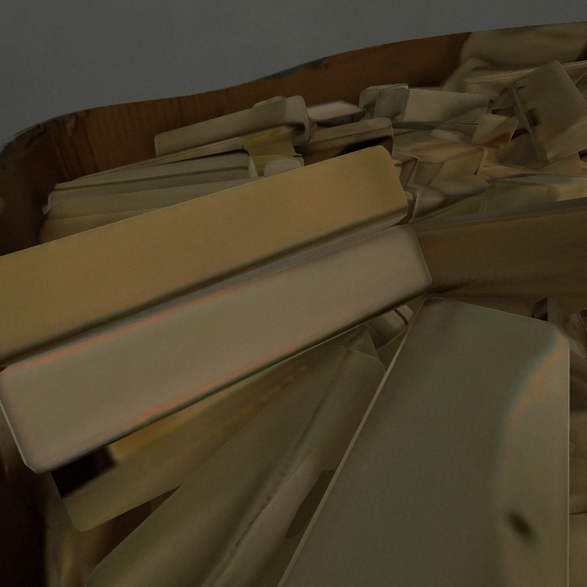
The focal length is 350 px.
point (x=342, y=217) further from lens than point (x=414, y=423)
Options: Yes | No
Yes
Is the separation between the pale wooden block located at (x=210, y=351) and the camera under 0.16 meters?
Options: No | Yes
Yes
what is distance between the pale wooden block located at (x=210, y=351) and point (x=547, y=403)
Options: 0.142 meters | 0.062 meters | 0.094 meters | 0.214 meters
0.062 meters
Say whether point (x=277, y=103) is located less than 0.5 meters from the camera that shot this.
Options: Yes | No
Yes
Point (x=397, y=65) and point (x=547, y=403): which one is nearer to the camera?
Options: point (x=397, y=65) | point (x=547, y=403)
point (x=547, y=403)
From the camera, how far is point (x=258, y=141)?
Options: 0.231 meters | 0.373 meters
0.231 meters
